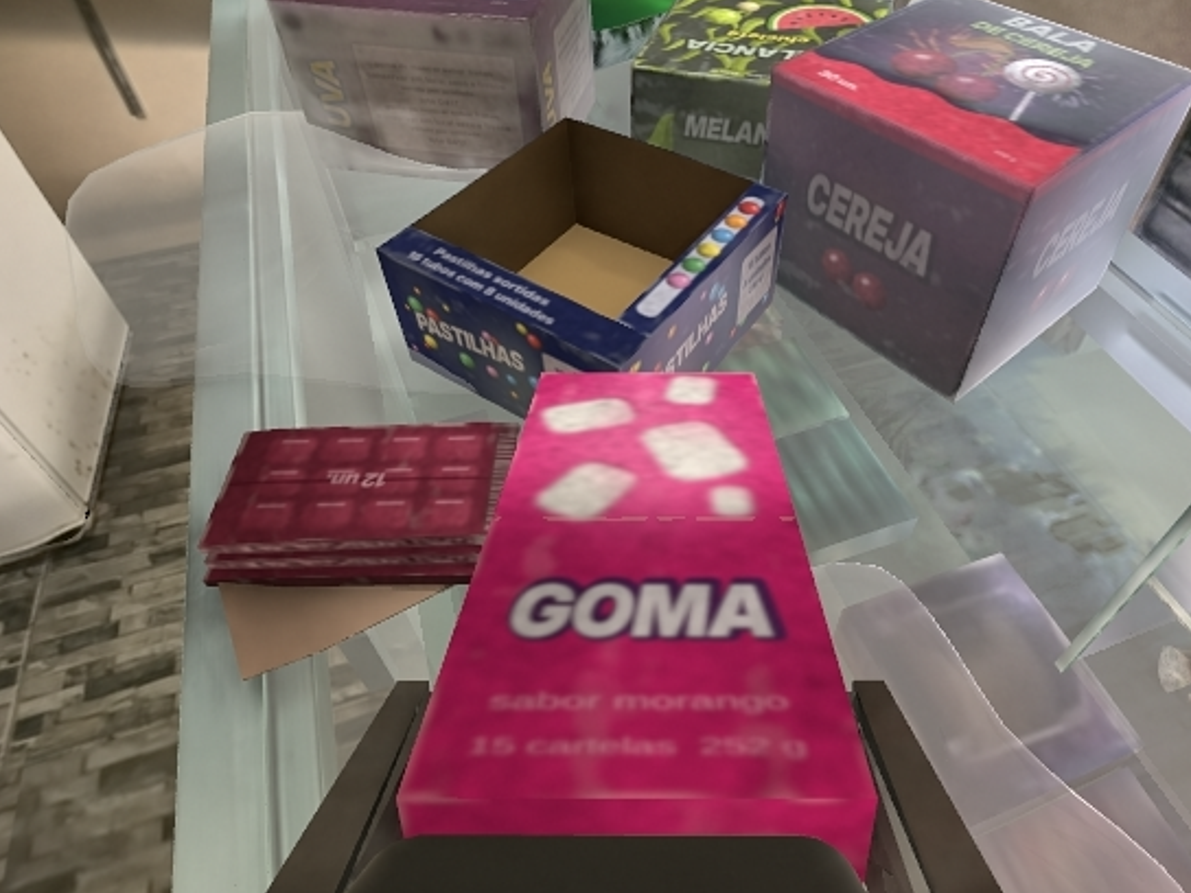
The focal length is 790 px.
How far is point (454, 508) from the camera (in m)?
0.265
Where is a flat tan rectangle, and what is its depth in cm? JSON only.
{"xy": [290, 618], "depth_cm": 26.1}
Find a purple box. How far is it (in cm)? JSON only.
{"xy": [517, 58], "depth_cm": 38.4}
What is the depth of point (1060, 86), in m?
0.298
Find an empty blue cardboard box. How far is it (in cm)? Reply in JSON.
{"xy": [548, 233], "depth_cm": 39.8}
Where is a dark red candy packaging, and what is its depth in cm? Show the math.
Pixel: (419, 491)
Opposite edges: (359, 427), (359, 586)
Apparent size = 586 - 427 = 159 px
Physical size ~ 5.8 cm
Distance from the camera = focal length * physical size / apparent size = 790 * 5.8 / 159 = 28.8 cm
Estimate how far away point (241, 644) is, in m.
0.251
